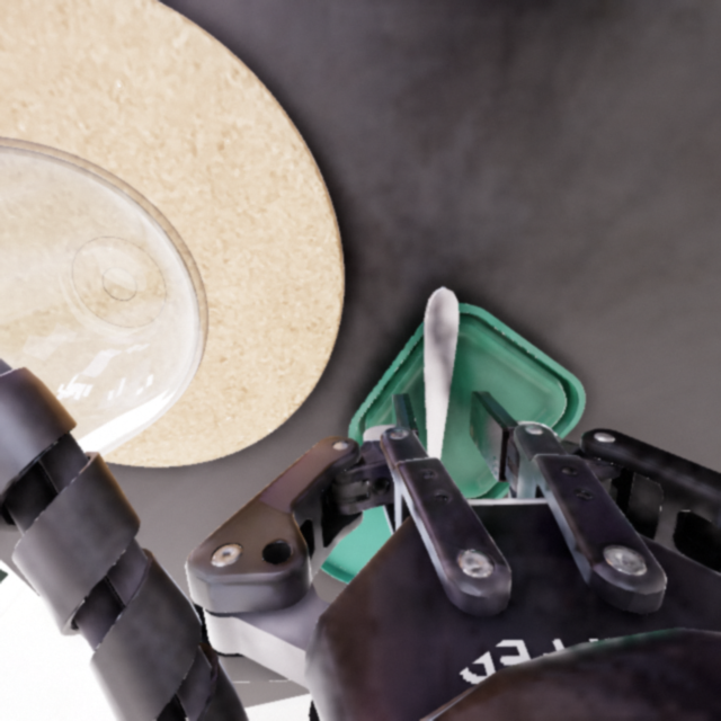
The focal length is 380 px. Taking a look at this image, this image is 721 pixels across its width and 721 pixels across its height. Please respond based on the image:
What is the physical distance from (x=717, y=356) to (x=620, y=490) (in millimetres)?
108

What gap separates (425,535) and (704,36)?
0.18 m

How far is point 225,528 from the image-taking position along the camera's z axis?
8.2cm

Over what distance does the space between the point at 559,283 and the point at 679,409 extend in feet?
0.31

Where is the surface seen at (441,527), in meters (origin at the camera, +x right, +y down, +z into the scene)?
(0.016, 0.033, 0.074)

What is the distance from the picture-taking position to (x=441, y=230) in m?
0.15

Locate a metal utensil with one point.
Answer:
(435, 318)

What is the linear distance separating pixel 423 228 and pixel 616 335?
0.10 meters

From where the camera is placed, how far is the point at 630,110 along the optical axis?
0.14m

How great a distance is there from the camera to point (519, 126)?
0.448ft

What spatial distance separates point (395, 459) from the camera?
0.11m

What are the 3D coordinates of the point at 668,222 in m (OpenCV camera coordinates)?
(0.123, -0.055, 0.150)

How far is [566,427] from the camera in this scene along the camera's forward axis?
0.18 m

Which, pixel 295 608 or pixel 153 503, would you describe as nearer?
pixel 295 608

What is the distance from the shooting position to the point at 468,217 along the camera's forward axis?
0.15m

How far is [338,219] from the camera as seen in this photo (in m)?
0.15

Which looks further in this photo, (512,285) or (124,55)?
(512,285)

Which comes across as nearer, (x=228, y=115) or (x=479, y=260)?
(x=228, y=115)
